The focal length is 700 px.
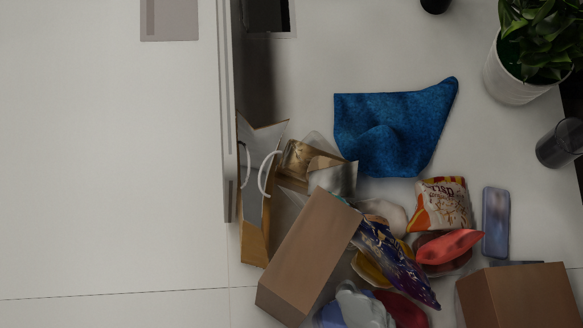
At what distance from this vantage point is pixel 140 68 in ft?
4.614

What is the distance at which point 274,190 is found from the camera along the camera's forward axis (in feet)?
4.422

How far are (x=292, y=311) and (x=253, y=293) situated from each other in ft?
0.720

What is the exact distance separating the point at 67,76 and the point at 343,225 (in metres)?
0.667

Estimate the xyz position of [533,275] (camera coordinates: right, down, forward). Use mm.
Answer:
(410, 190, 1188)

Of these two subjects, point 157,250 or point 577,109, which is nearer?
point 157,250

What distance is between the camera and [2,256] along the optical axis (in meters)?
1.269

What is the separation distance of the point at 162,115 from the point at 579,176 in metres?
1.440

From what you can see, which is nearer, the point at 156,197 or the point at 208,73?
the point at 156,197

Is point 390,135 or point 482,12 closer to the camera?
point 390,135

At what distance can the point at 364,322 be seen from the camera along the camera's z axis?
1083 millimetres

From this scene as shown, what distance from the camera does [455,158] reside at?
4.586 ft

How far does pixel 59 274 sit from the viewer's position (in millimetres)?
1267

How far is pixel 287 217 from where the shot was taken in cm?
133.3

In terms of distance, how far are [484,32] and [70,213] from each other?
3.029 ft

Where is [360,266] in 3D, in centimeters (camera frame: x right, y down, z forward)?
(12.2, 18.2, 124.7)

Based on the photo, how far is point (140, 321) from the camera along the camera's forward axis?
125.3cm
